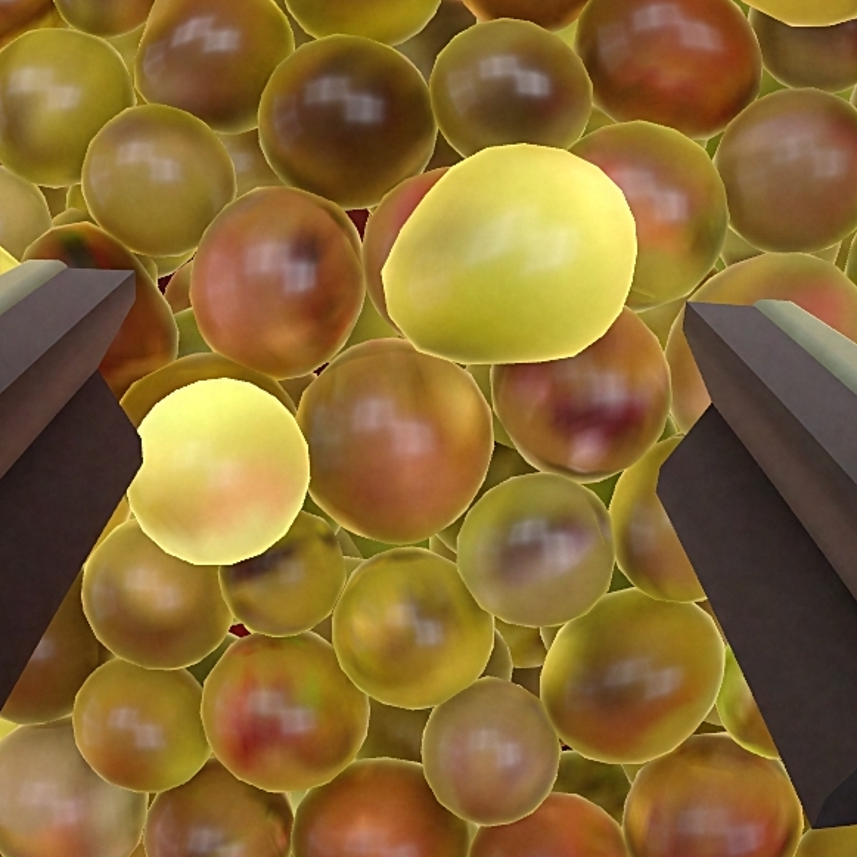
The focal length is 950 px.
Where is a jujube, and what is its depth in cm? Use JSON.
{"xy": [561, 266], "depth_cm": 13.4}
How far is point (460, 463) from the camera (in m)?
0.17
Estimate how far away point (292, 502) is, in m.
0.15
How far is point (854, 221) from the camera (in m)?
0.17
